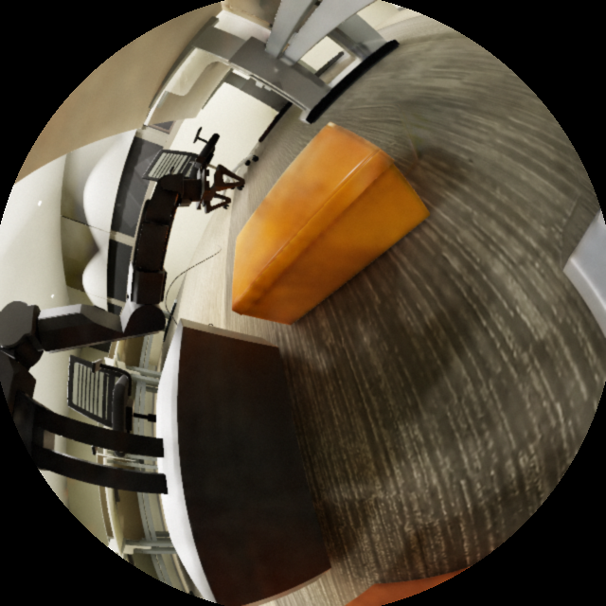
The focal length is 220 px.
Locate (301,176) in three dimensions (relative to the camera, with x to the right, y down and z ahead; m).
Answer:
(-0.003, -0.234, 0.352)

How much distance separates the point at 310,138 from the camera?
2.756 feet

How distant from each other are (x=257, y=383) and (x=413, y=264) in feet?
1.117

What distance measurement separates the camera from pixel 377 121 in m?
0.478

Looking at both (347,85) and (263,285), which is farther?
(347,85)

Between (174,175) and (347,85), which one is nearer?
(174,175)

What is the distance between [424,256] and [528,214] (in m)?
0.193

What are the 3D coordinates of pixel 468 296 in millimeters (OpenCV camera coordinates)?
(225, -8, 234)

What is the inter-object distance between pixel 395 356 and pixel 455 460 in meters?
0.185

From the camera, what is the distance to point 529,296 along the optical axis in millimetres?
161

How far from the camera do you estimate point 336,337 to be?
407 mm

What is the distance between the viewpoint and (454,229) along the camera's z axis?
0.267 meters

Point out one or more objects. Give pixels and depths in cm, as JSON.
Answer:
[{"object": "orange box", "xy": [365, 223], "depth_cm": 30.6}, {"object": "chair", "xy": [106, 384], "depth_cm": 101.8}]

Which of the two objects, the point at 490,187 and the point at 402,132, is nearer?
the point at 490,187

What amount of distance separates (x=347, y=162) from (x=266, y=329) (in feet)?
1.610

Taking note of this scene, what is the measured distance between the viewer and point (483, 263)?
222 mm

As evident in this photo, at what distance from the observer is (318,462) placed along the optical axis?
34.0 cm

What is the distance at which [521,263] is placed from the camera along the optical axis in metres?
0.175
